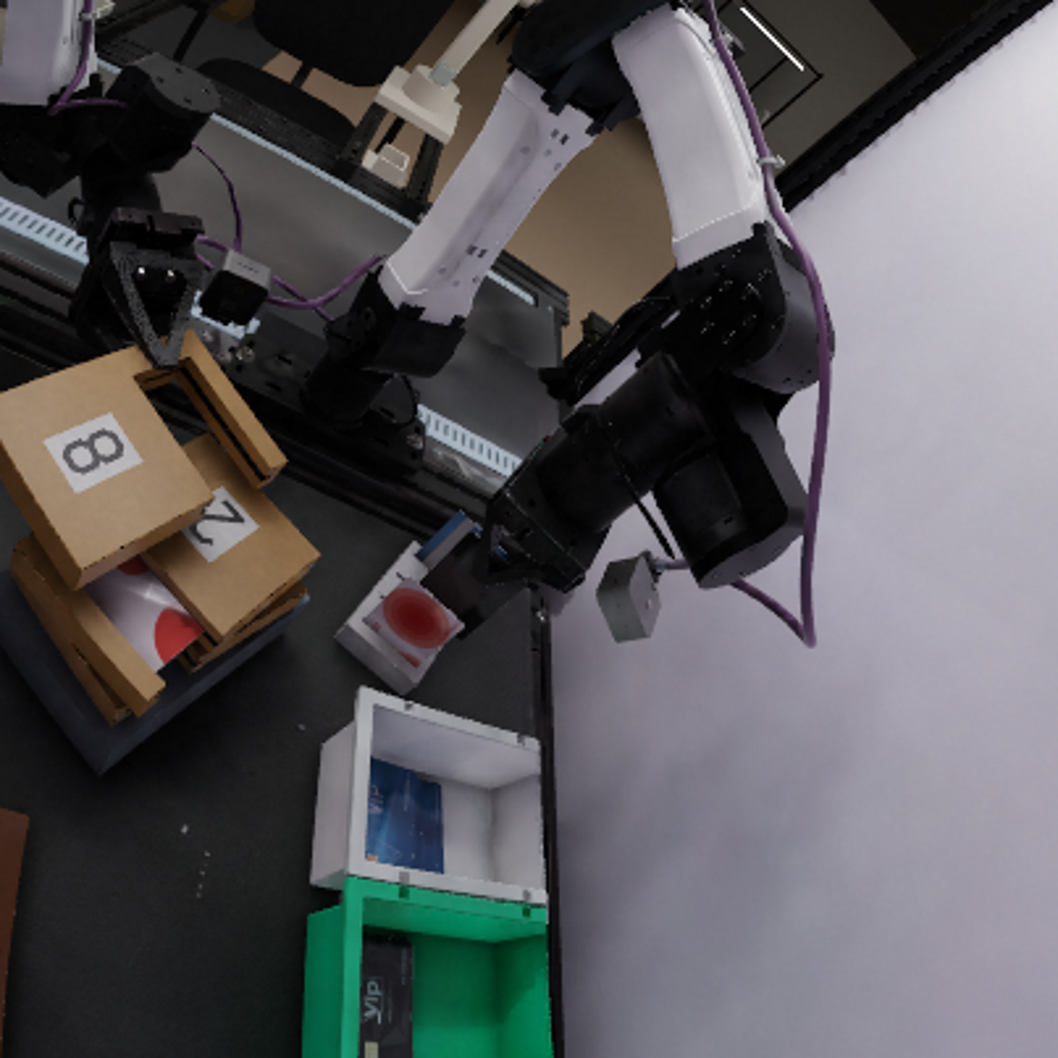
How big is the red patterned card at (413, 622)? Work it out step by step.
Actual span ≈ 5.3 cm
Endpoints: (387, 596), (439, 648)
Span in pixels = √((439 − 387)² + (648 − 596)²) = 74 px
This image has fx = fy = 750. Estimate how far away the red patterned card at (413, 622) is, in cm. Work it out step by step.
Distance from the camera = focal length × actual span / span in pixels = 750 × 5.3 / 74 = 53.7 cm
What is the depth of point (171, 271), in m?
0.392
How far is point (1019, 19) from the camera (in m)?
0.508
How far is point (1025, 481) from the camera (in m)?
0.424
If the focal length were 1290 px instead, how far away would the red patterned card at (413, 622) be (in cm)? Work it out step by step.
Distance from the camera = focal length × actual span / span in pixels = 1290 × 5.3 / 74 = 92.4 cm
